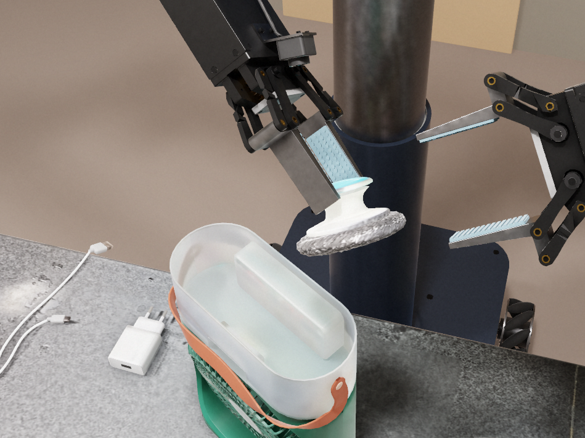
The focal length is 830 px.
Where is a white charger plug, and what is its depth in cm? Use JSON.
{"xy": [134, 355], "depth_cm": 94.2}
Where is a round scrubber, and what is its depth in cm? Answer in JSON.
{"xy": [361, 230], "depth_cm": 61.9}
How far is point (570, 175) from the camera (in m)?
0.583
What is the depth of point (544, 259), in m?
0.596
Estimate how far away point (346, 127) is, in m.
1.193
